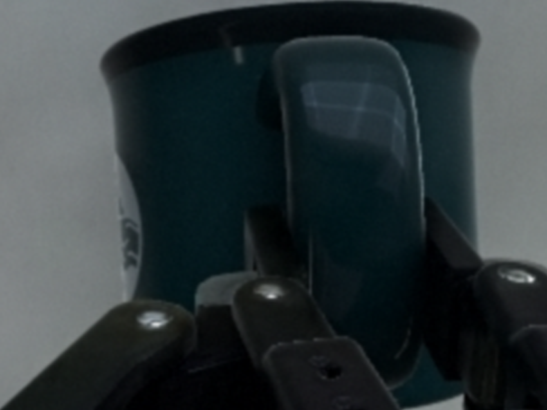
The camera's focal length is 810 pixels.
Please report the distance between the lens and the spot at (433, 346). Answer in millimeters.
151 millimeters.
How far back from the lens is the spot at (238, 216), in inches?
7.3 inches.
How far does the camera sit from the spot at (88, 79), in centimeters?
30.1 centimeters.
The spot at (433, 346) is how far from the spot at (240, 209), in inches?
2.2 inches.
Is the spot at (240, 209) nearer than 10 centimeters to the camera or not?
No.
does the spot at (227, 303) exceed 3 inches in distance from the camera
Yes.
